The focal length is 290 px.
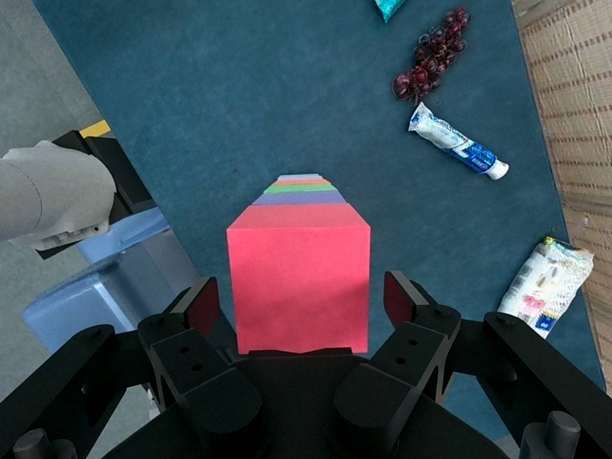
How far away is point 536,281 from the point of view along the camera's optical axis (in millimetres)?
548

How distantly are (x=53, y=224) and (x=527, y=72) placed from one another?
2.696 feet

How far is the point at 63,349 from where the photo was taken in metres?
0.086

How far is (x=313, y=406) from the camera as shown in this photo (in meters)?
0.065

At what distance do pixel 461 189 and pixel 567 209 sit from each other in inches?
21.45

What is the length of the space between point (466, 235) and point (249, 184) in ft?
1.442

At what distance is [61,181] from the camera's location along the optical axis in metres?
0.435

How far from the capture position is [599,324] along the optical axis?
36.38 inches

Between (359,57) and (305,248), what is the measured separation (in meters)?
0.470

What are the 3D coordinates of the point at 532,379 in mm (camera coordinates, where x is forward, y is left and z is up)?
(72, -58, -38)

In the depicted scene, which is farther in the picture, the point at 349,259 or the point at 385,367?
the point at 349,259

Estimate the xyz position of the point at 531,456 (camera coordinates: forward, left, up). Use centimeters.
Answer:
(5.9, -4.7, -4.7)

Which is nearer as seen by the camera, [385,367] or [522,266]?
[385,367]

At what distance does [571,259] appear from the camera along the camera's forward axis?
20.70 inches

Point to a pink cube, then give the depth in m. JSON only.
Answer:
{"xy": [310, 263], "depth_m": 0.143}

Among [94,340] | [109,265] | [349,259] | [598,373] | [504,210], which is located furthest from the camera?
[598,373]

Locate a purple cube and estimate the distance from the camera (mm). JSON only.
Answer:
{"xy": [274, 198], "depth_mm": 238}

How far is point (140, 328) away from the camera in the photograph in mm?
96

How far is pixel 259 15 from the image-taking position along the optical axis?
0.471 m

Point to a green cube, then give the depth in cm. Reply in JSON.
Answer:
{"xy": [323, 187], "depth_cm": 29.6}
